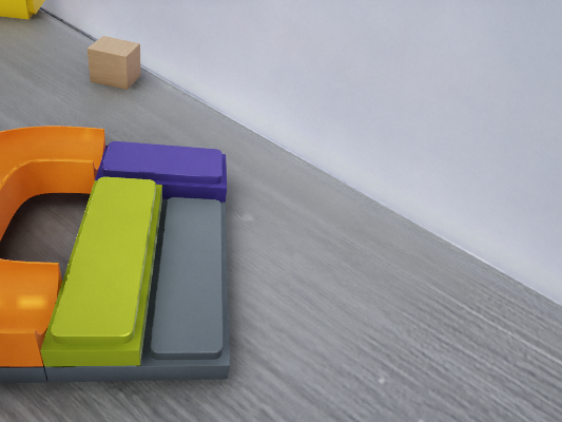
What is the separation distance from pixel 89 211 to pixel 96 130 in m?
0.061

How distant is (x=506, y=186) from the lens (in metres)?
0.274

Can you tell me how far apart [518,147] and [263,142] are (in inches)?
6.17

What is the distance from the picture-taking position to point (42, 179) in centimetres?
23.0

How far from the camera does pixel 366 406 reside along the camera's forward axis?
0.185 m

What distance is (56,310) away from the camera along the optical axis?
0.174 m

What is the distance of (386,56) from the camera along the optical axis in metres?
0.287

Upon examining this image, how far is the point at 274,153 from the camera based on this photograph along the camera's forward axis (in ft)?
1.038

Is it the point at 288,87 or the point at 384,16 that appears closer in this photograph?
the point at 384,16

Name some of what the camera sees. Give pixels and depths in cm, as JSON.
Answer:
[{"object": "small brown wooden block", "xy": [121, 63], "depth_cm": 33.8}, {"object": "green rectangular block", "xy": [112, 285], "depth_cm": 18.1}]

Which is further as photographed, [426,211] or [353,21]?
[426,211]

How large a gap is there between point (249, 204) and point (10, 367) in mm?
141

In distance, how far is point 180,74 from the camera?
41.0 cm

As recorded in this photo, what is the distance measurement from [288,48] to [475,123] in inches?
5.35

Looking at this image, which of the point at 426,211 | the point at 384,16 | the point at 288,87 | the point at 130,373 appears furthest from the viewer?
the point at 288,87

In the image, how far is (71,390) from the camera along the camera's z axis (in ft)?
0.567

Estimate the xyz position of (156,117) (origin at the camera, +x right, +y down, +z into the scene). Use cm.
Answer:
(-8.4, -6.3, 32.8)

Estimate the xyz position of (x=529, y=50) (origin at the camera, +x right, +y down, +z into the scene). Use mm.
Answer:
(125, -81, 238)
